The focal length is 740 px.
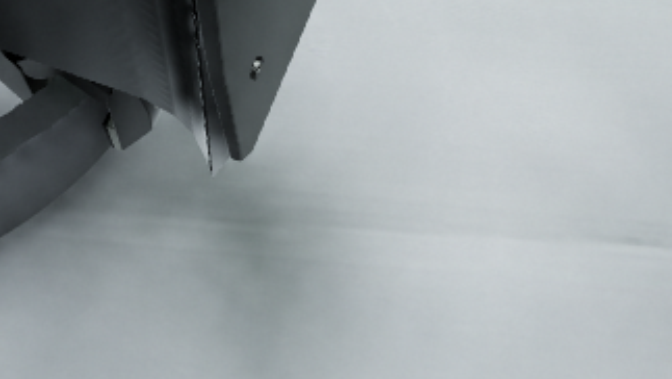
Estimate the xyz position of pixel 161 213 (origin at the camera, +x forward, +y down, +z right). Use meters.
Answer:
(0.262, 0.009, -0.063)

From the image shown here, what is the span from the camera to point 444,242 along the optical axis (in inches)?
11.22

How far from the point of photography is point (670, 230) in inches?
12.44

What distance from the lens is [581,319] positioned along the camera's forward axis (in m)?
0.277

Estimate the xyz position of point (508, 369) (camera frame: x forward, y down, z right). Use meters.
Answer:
(0.256, 0.054, 0.050)

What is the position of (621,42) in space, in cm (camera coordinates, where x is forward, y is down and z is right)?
(40.0, -7.4, 13.5)

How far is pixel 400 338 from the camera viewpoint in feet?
0.832

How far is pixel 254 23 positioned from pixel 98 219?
0.160m

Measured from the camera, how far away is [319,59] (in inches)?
13.46

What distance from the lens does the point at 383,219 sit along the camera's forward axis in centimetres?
28.6

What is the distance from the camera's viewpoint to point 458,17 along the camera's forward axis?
38.8 centimetres

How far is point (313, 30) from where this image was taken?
0.356 meters

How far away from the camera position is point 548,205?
310 mm
